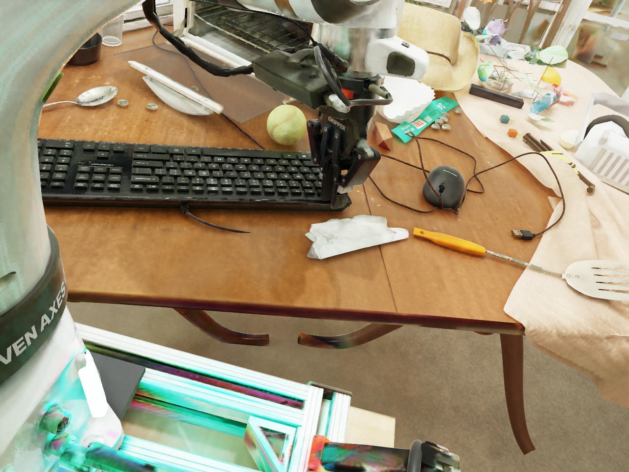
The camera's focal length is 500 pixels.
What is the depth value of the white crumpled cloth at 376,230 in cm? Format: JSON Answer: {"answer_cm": 70.2}
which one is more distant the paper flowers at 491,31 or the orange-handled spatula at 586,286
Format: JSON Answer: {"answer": "paper flowers"}
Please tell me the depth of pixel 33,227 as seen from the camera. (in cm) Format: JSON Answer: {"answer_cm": 24.1}
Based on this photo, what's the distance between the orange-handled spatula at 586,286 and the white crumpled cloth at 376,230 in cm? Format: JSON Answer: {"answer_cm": 29.6}
